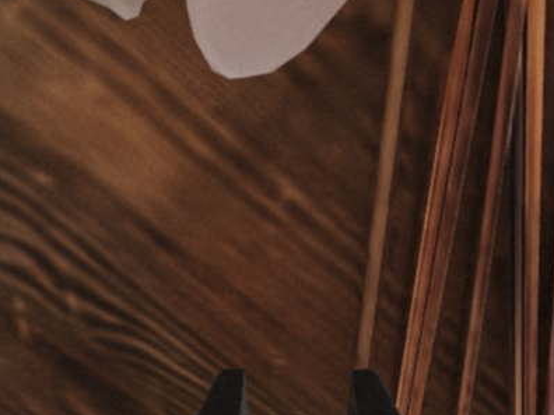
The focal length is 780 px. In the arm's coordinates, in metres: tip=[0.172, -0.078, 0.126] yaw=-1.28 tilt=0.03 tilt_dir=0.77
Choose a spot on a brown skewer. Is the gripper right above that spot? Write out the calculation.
Brown skewer: pixel (399, 39)
Going straight down, the gripper lands at: (299, 184)
Error right in the picture ≈ 0.015 m
Error up in the picture ≈ 0.030 m
Picture right, in the arm's axes = (cos(yaw), sin(yaw)) = (cos(-1.28), sin(-1.28)) = (0.287, -0.958)
Picture up, in the arm's axes = (-sin(yaw), cos(yaw)) = (0.958, 0.287)
Move = error right · picture right + error up · picture up = 0.015 · (0.287, -0.958) + 0.030 · (0.958, 0.287) = (0.033, -0.006) m
New position = tip + move = (0.172, -0.078) + (0.033, -0.006) = (0.205, -0.084) m
Distance to move = √(0.033² + (-0.006)²) = 0.034 m
Lined up (within 0.02 m)? 0.034 ≥ 0.02, so no
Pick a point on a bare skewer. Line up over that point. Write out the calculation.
Bare skewer: pixel (495, 173)
Going straight down, the gripper lands at: (299, 184)
Error right in the picture ≈ 0.034 m
Error up in the picture ≈ 0.005 m
Picture right, in the arm's axes = (cos(yaw), sin(yaw)) = (cos(-1.28), sin(-1.28)) = (0.287, -0.958)
Picture up, in the arm's axes = (-sin(yaw), cos(yaw)) = (0.958, 0.287)
Move = error right · picture right + error up · picture up = 0.034 · (0.287, -0.958) + 0.005 · (0.958, 0.287) = (0.015, -0.031) m
New position = tip + move = (0.172, -0.078) + (0.015, -0.031) = (0.187, -0.109) m
Distance to move = √(0.015² + (-0.031)²) = 0.034 m
Lined up before the move (within 0.02 m)? 0.034 ≥ 0.02, so no
